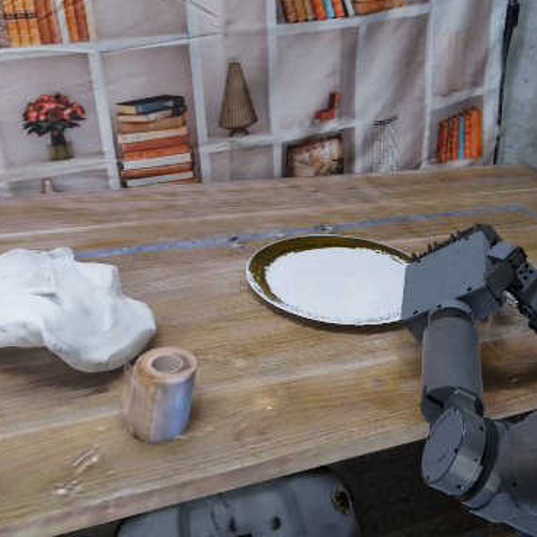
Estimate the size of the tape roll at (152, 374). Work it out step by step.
Actual size ≈ 8.5 cm
Opposite edges: (149, 442), (163, 347)
Apparent size = √((163 - 149)² + (442 - 347)²) = 96 px
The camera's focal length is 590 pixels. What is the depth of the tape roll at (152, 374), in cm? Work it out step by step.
Distance = focal length × actual size / apparent size = 590 × 8.5 / 96 = 52.2 cm
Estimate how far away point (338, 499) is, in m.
1.37
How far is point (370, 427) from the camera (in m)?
0.57
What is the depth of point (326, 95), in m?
1.20
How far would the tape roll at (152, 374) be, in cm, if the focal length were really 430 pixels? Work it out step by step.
Distance = focal length × actual size / apparent size = 430 × 8.5 / 96 = 38.1 cm
